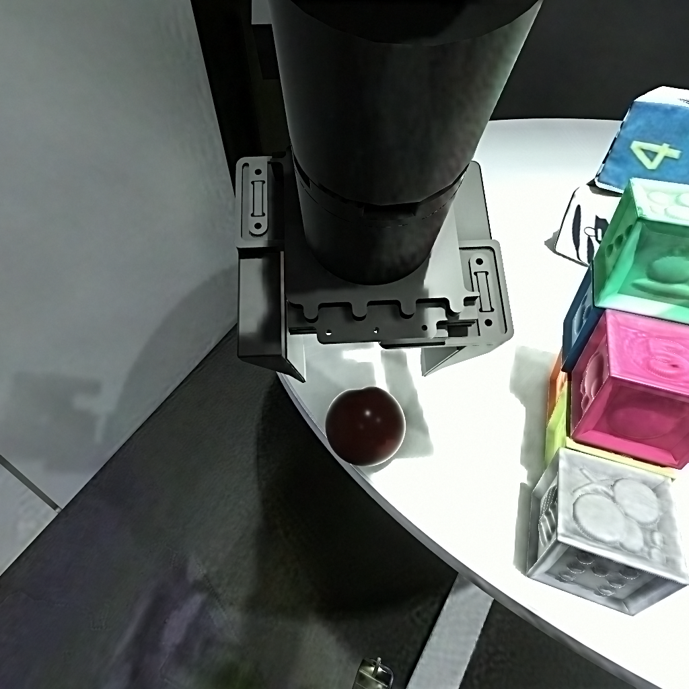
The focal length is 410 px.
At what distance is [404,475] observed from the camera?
0.276 metres

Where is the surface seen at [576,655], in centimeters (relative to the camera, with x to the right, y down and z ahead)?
(44.7, 59.9, 78.6)

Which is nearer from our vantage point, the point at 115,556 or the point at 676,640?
the point at 676,640

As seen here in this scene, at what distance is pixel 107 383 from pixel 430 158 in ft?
3.766

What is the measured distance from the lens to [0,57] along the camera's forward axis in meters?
0.682

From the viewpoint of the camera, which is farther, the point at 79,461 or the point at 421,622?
the point at 79,461

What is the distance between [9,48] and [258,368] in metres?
0.927

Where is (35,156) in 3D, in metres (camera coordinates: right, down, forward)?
(-0.581, -0.354, 0.767)

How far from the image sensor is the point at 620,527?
0.195 metres

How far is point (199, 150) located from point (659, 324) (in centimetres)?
121.1

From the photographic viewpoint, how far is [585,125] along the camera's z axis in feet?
2.706

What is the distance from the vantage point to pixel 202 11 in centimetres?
104.0

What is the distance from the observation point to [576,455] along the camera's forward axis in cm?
22.3

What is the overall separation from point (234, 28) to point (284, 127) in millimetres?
279

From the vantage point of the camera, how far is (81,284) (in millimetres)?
913

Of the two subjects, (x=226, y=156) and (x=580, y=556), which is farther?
(x=226, y=156)

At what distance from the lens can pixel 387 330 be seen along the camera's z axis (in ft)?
0.556
